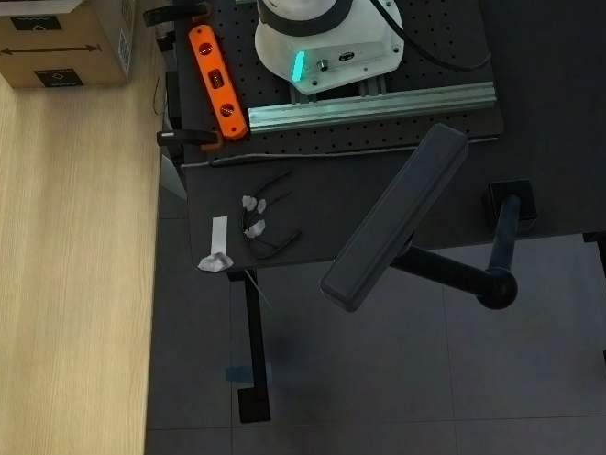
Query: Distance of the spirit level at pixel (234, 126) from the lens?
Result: 1.23 m.
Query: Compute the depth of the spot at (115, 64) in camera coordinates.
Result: 1.36 m.
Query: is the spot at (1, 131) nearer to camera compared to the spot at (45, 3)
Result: No.
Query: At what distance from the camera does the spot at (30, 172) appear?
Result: 1.39 m.
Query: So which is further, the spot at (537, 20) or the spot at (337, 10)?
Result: The spot at (537, 20).
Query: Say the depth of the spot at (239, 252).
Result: 1.21 m.
